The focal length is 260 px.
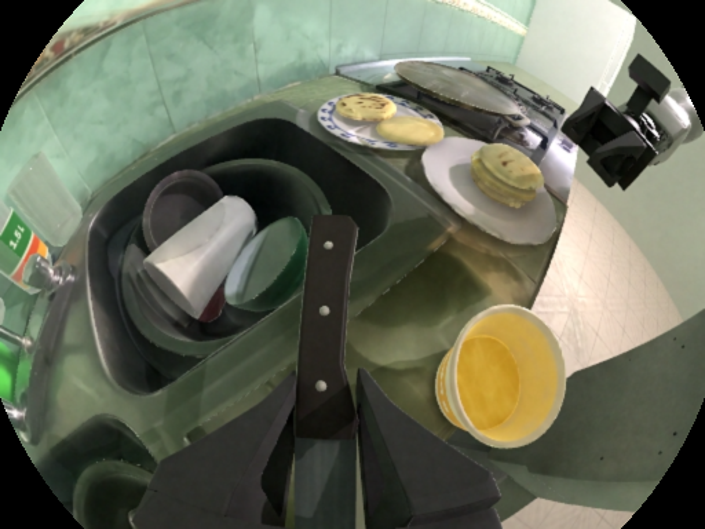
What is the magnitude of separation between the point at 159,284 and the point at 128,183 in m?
0.179

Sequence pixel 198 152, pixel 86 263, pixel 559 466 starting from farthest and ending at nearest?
pixel 198 152
pixel 86 263
pixel 559 466

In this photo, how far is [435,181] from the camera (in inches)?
11.87

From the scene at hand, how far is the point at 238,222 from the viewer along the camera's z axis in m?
0.359

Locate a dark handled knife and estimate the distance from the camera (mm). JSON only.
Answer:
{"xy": [332, 400], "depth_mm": 91}

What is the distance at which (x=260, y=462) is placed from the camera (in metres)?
0.048

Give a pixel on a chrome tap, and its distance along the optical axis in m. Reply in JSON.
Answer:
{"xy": [65, 272], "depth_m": 0.193}

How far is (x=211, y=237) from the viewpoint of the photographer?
0.320 m

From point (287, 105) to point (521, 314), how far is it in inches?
19.80

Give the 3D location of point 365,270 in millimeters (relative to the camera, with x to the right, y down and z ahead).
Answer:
(12, 6, 245)

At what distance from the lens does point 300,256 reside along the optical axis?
299 millimetres

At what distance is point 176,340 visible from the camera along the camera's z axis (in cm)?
23.9

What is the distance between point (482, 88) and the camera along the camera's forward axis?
48.7 centimetres

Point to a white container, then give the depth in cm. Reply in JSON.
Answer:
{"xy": [197, 276], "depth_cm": 29.6}

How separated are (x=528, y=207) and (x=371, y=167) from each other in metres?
0.238

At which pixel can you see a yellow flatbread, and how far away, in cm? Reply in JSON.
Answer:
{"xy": [506, 201], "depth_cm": 30.3}

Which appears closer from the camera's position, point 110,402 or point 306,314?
point 306,314

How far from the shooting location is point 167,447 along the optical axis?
0.142 m

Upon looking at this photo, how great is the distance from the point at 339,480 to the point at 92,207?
20.15 inches

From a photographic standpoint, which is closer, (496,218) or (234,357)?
(234,357)

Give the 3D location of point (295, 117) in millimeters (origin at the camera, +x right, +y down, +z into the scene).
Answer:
(-100, -257, 398)

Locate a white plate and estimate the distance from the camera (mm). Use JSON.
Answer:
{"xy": [455, 192], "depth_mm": 302}
